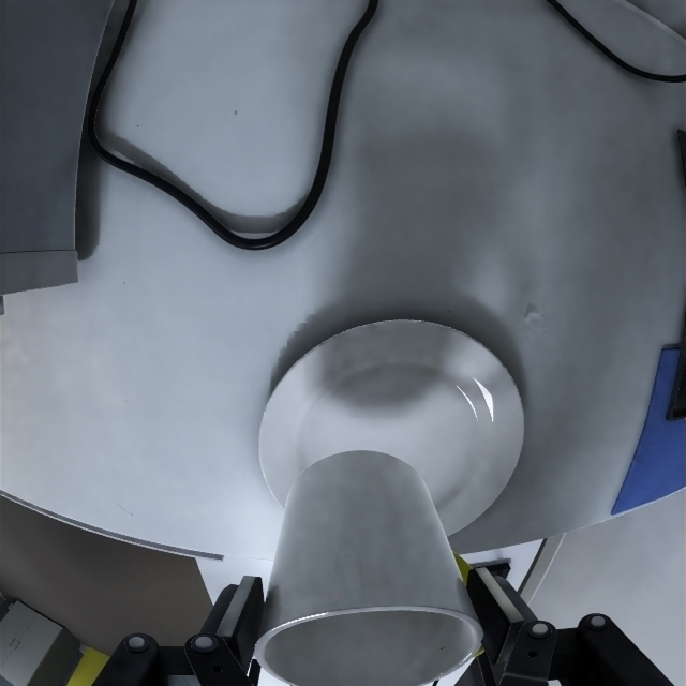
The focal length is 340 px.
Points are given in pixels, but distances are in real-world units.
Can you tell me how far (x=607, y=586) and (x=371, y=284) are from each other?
5.380 ft

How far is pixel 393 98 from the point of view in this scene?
0.183 metres

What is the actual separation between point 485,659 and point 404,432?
781 millimetres

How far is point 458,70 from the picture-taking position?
0.175 m

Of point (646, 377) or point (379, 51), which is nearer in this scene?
point (379, 51)

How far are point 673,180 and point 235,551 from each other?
542 mm

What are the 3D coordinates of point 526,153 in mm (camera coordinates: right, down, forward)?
(128, -132, 189)

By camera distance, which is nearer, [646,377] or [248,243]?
[248,243]

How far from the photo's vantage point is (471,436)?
0.231 metres

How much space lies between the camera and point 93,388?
23.3cm

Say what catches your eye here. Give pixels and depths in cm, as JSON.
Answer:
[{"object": "blue cloth", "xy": [645, 475], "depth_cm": 24.8}, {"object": "white mug", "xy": [342, 517], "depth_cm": 11.7}, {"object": "black power cable", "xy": [191, 204], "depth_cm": 19.4}]

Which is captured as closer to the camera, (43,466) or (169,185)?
(169,185)

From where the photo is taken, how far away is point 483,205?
7.84 inches

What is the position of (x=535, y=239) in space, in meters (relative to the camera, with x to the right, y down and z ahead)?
(0.133, -0.072, 0.203)

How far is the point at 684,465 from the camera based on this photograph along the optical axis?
0.817ft

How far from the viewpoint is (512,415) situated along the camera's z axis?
8.40 inches

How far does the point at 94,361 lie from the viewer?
8.95 inches

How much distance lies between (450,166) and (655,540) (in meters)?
1.394
